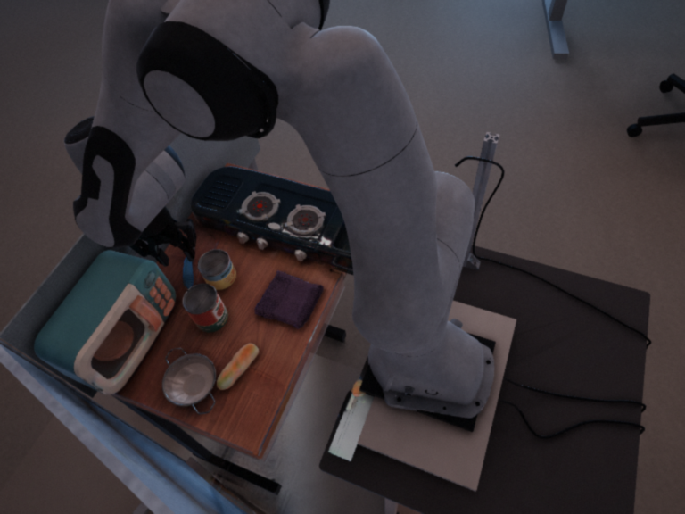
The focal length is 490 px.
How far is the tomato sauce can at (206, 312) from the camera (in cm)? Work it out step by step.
Physical span: about 10.0 cm
Opposite edges: (192, 286), (217, 330)
Span in pixels = sqrt((217 - 192)^2 + (330 - 286)^2) = 51 px
Depth = focal length * physical span / span in pixels = 490 * 10.0 / 51 = 96.1 cm
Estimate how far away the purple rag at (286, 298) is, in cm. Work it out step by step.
Physical span: about 10.7 cm
Opposite edges: (265, 291), (313, 308)
Span in pixels = sqrt((313 - 265)^2 + (308 - 291)^2) = 51 px
Depth = focal length * physical span / span in pixels = 490 * 10.7 / 51 = 102.8 cm
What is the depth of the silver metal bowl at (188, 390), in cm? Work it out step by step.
Physical span: about 9.6 cm
Opposite edges: (181, 405), (199, 354)
Span in pixels = sqrt((199 - 181)^2 + (405 - 354)^2) = 54 px
Depth = focal length * physical span / span in pixels = 490 * 9.6 / 54 = 87.1 cm
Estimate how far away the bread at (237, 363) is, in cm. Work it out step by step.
Physical span: about 10.0 cm
Opposite edges: (218, 388), (254, 344)
Span in pixels = sqrt((254 - 218)^2 + (388 - 344)^2) = 57 px
Depth = focal length * physical span / span in pixels = 490 * 10.0 / 57 = 86.0 cm
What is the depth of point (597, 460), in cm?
80.3
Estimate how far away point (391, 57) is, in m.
2.61
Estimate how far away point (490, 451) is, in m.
0.82
